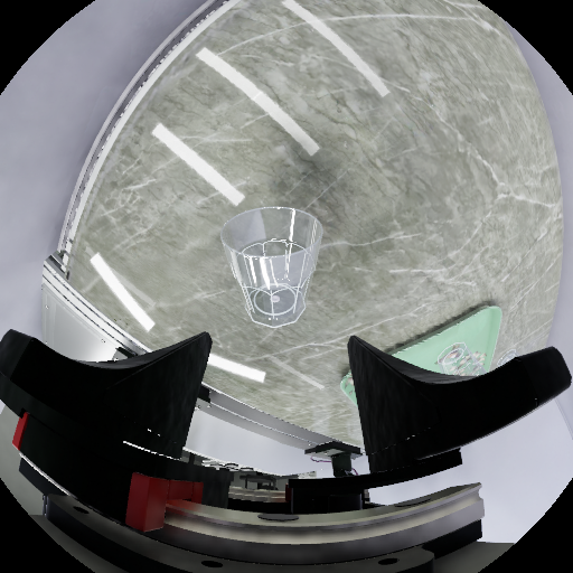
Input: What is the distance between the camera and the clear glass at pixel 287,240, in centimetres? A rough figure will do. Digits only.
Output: 23
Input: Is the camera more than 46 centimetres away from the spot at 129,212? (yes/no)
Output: no
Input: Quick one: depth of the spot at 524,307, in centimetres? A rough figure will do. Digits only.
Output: 30
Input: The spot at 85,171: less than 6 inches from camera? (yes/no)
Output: no
